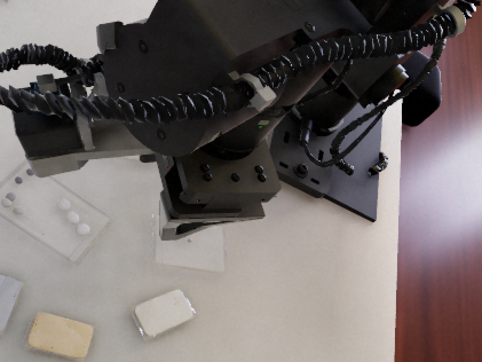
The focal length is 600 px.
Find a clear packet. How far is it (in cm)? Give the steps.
Position in the image: (18, 196)
Edges: (2, 180), (96, 244)
Size in pixels = sqrt((96 - 2)^2 + (244 - 180)^2) = 114 px
Real size: about 7.6 cm
Distance = focal length * real size / size in pixels = 600 * 7.6 / 114 = 40.0 cm
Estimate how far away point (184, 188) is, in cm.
33.8
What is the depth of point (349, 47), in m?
0.241
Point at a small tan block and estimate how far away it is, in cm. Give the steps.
Position in the image: (79, 339)
Edges: (27, 328), (91, 345)
Size in pixels = sqrt((91 - 27)^2 + (345 - 328)^2) = 66 px
Real size: about 4.0 cm
Distance = focal length * real size / size in pixels = 600 * 4.0 / 66 = 36.4 cm
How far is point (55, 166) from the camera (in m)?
0.332
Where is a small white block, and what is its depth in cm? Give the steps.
Position in the image: (158, 320)
Edges: (136, 324), (188, 300)
Size in pixels = sqrt((188 - 136)^2 + (324 - 300)^2) = 57 px
Real size: about 4.4 cm
Distance = focal length * real size / size in pixels = 600 * 4.4 / 57 = 46.3 cm
